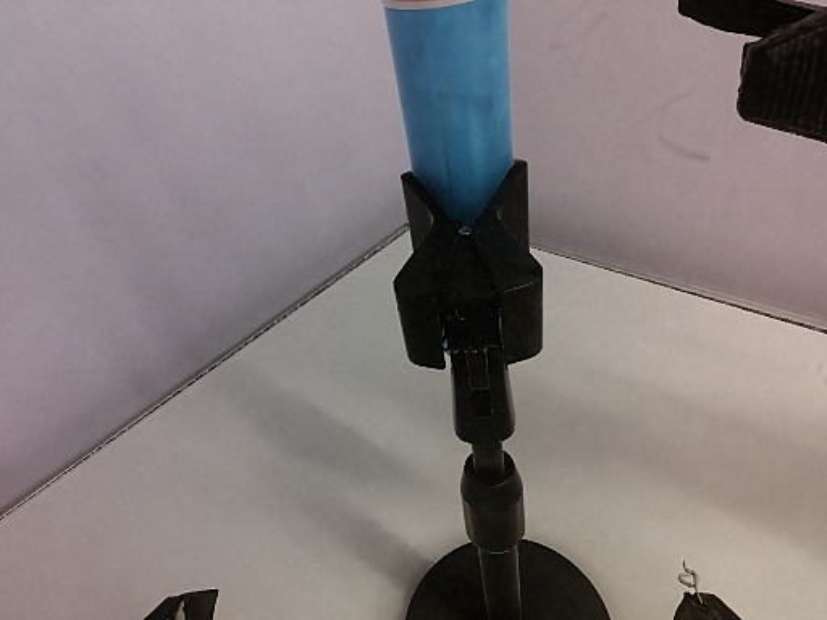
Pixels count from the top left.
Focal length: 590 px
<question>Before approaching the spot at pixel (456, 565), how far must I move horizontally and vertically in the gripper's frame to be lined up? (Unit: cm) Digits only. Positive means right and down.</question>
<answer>1.6, 19.3</answer>
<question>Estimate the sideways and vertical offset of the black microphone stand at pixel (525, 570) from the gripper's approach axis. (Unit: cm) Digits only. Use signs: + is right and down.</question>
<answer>5.3, 18.8</answer>
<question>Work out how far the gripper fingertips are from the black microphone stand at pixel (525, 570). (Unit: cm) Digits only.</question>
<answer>25.7</answer>
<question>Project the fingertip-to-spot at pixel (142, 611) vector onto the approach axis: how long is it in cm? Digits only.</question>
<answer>17.1</answer>
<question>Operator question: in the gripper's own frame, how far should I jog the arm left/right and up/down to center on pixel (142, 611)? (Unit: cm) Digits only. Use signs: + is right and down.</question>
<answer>-17.2, 23.8</answer>
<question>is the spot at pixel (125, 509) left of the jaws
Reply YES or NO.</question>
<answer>YES</answer>
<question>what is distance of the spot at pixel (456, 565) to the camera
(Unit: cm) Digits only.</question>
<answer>33.3</answer>
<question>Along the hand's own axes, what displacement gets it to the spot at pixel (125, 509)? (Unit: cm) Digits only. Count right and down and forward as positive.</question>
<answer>-21.6, 23.0, 24.3</answer>
